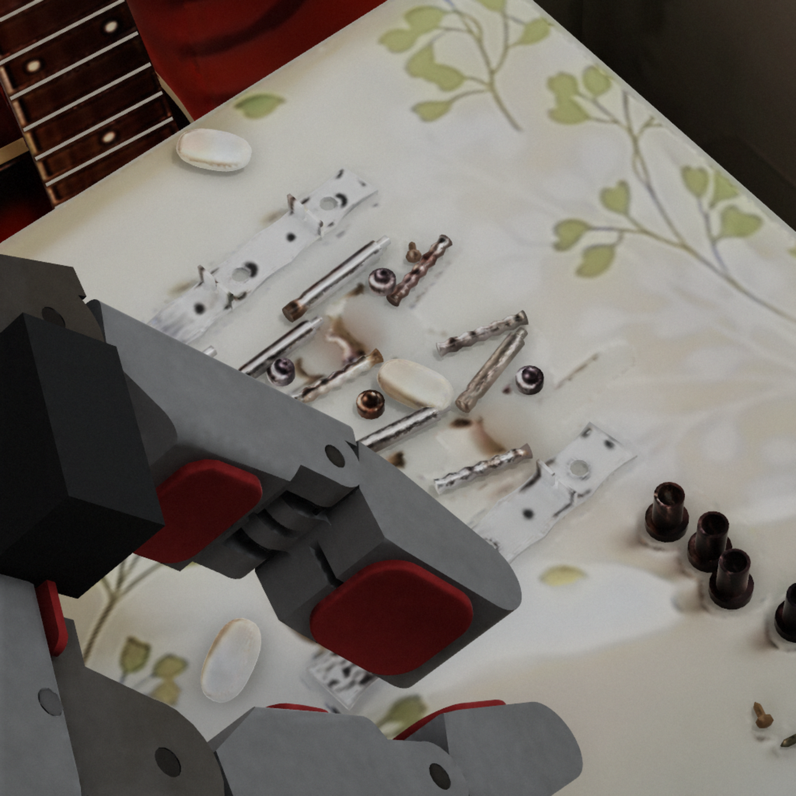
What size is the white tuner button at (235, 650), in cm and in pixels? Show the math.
True size ≈ 2.1 cm
Opposite edges: (211, 699), (250, 621)
Apparent size = √((250 − 211)² + (699 − 621)²) = 87 px
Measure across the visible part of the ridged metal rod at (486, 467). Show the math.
True size ≈ 2.7 cm
Opposite edges: (434, 487), (531, 450)
Apparent size = √((531 − 434)² + (487 − 450)²) = 104 px
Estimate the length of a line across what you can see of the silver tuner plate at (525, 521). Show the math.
True size ≈ 1.4 cm
Opposite edges: (535, 470), (570, 510)
Apparent size = √((570 − 535)² + (510 − 470)²) = 53 px
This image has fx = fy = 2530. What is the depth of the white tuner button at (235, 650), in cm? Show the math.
Depth = focal length × true size / apparent size = 2530 × 2.1 / 87 = 61.1 cm
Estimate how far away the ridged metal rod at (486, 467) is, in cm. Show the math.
Depth = focal length × true size / apparent size = 2530 × 2.7 / 104 = 65.7 cm
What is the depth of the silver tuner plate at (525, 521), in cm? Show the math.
Depth = focal length × true size / apparent size = 2530 × 1.4 / 53 = 66.8 cm
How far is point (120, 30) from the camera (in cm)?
87.9
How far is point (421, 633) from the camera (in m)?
0.561
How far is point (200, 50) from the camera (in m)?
1.005
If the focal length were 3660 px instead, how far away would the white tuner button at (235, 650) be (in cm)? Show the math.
Depth = focal length × true size / apparent size = 3660 × 2.1 / 87 = 88.3 cm
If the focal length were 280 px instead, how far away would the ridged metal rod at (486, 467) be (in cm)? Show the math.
Depth = focal length × true size / apparent size = 280 × 2.7 / 104 = 7.3 cm
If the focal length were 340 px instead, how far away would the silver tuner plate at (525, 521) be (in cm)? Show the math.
Depth = focal length × true size / apparent size = 340 × 1.4 / 53 = 9.0 cm
